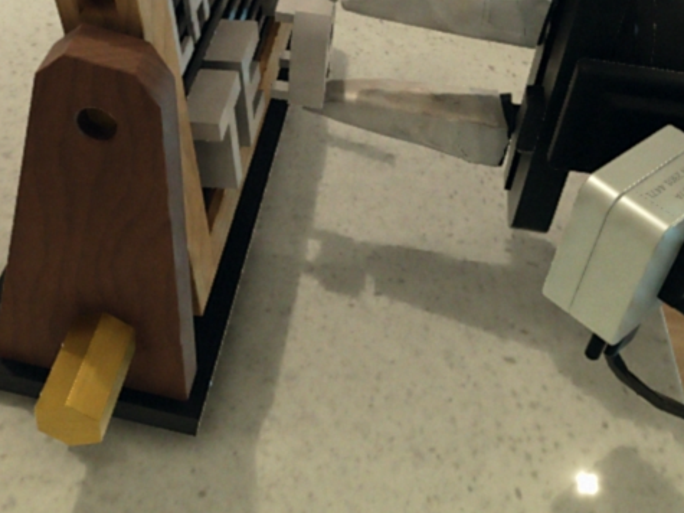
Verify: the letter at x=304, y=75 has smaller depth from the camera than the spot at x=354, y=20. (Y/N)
Y
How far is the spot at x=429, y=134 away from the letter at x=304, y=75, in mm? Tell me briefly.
Straight-line distance, the spot at x=429, y=134 to the letter at x=304, y=75: 46mm.
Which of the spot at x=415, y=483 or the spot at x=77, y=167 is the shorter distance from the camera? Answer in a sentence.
Comparing the spot at x=415, y=483 and the spot at x=77, y=167, the smaller distance from the camera belongs to the spot at x=77, y=167.
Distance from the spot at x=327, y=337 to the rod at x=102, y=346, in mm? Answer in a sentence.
The Euclidean distance from the rod at x=102, y=346 to the spot at x=327, y=337 measures 92mm.
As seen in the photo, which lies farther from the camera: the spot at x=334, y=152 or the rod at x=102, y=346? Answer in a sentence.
Of the pair the spot at x=334, y=152 and the rod at x=102, y=346, the one farther out is the spot at x=334, y=152.
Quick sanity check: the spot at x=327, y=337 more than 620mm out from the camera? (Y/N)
N
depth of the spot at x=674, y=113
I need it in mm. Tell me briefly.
The spot at x=674, y=113 sits 250mm from the camera.
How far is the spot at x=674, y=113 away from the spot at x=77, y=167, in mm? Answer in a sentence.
The straight-line distance between the spot at x=674, y=113 and the spot at x=77, y=167 is 162mm.
